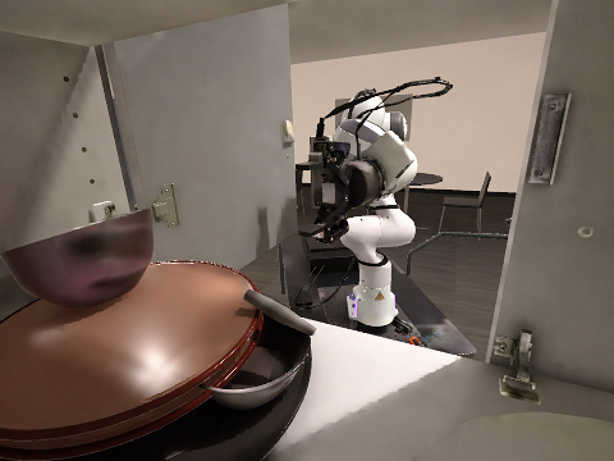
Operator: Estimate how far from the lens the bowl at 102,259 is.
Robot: 0.223 m
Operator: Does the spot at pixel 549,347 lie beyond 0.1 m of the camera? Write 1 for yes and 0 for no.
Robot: 1
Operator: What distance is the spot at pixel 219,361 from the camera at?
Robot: 0.186 m
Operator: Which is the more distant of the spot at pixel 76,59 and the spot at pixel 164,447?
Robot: The spot at pixel 76,59
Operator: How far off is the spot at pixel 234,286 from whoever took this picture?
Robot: 0.274 m
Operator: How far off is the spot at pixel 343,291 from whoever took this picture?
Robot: 1.452 m
